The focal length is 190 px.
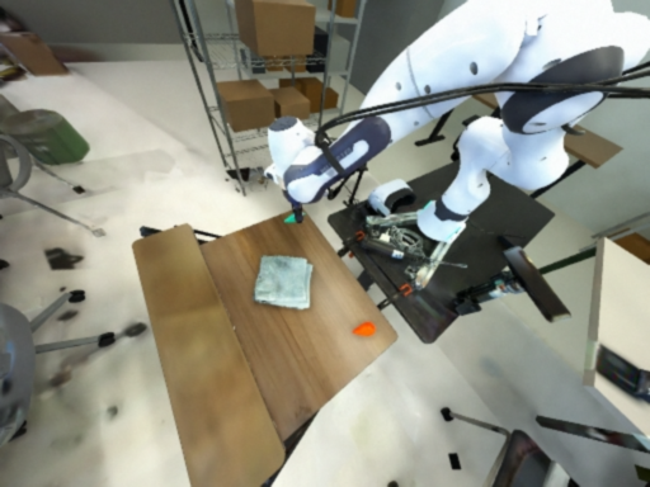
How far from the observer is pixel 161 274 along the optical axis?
50.0cm

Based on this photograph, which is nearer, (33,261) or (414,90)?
(414,90)

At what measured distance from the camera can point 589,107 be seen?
238 mm

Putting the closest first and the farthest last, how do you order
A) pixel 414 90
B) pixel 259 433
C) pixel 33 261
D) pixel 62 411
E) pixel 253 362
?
pixel 414 90
pixel 259 433
pixel 253 362
pixel 62 411
pixel 33 261

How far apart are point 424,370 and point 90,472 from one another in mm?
1690

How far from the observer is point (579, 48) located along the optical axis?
216mm

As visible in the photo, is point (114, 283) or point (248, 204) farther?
point (248, 204)

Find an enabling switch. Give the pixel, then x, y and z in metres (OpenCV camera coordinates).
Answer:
[368,242], at (0.167, -0.002, 0.737)

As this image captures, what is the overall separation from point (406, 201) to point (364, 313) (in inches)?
20.45

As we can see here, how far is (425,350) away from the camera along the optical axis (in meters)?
1.289

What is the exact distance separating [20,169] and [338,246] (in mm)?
1873

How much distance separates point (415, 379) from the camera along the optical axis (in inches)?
46.87

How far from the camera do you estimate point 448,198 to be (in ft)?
2.167

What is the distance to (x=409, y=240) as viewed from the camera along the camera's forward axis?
0.816m

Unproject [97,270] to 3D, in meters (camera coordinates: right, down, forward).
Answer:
(-1.474, 0.177, 1.250)

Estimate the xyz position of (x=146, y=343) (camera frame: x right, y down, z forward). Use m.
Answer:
(-1.006, 0.562, 1.090)

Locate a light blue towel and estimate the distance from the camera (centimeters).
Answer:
(277, 273), 66.0 centimeters

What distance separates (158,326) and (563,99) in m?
0.783

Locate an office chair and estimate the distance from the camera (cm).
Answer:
[22,353], 74.8 cm

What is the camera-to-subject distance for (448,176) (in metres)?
1.153
